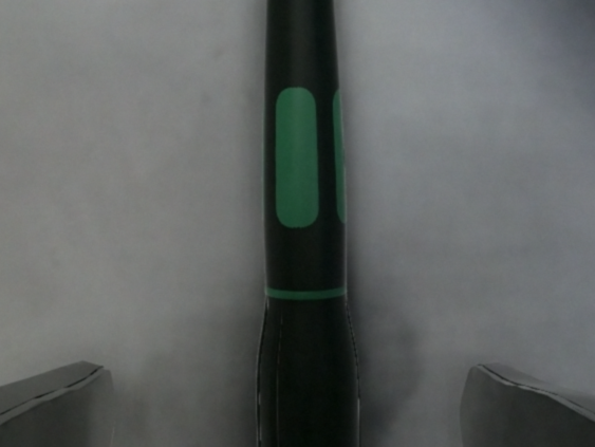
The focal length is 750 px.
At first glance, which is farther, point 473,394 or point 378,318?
point 378,318

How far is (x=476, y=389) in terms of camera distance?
0.11m

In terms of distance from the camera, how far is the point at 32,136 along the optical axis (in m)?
0.12

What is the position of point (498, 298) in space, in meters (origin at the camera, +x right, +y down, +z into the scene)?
(0.033, 0.012, 0.127)

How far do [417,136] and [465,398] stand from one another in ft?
0.14

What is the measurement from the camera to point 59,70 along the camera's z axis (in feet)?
0.40

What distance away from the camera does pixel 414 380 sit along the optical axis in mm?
129

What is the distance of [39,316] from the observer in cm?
12.7

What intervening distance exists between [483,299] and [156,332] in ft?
0.18

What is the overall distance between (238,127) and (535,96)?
48 mm

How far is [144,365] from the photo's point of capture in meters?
0.13

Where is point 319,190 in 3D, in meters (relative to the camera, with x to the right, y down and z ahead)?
(0.003, -0.005, 0.111)

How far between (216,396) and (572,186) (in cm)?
6.9

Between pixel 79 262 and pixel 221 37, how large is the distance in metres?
0.04

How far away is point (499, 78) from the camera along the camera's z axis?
0.12 metres

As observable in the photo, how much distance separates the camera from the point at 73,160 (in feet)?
0.40

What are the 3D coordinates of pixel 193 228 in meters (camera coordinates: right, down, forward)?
(-0.017, 0.001, 0.125)

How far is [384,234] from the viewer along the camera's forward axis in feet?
0.41
